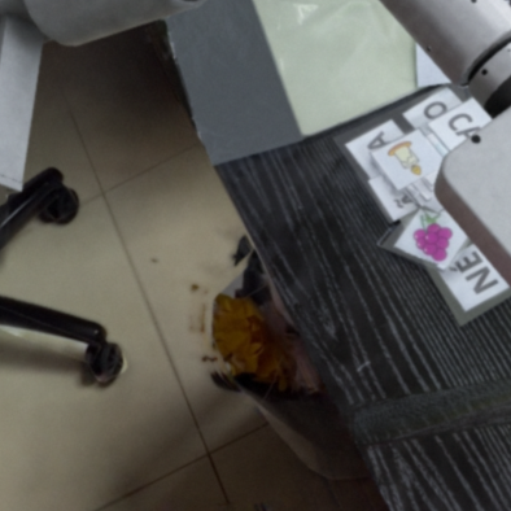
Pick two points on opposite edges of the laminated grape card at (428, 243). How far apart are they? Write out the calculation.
Physical span ≈ 6.1 cm
Edge pixels: (397, 227), (458, 260)
Span in the image = √((458 - 397)² + (260 - 227)²) = 69 px
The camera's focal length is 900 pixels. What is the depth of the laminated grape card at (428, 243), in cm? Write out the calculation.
Distance from the camera = focal length × physical span / span in the image = 900 × 6.1 / 69 = 79.6 cm
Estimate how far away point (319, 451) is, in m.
1.309
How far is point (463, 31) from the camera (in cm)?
52.2
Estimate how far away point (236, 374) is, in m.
1.130
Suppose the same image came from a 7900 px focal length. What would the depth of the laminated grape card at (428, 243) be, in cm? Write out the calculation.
Distance from the camera = focal length × physical span / span in the image = 7900 × 6.1 / 69 = 698.4 cm
